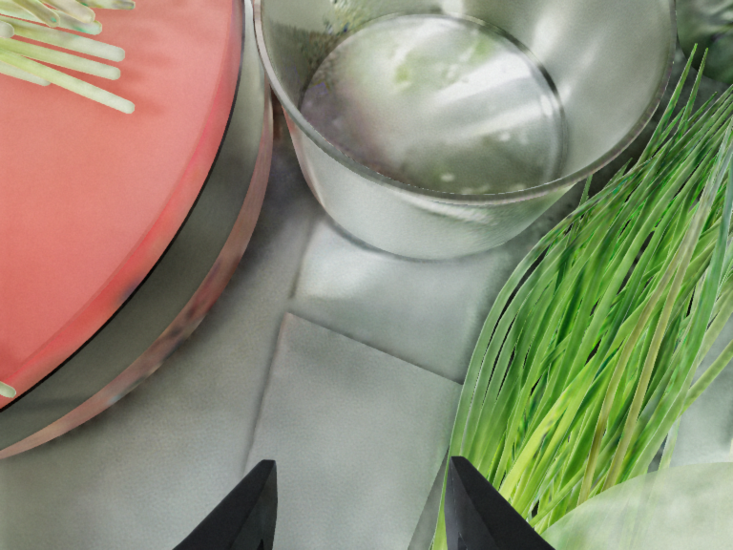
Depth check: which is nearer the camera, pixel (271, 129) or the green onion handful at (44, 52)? green onion handful at (44, 52)
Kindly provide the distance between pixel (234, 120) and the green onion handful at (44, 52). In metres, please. 0.078
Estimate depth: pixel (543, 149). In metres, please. 0.350
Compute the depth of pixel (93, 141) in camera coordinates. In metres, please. 0.213
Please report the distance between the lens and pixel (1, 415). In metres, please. 0.213
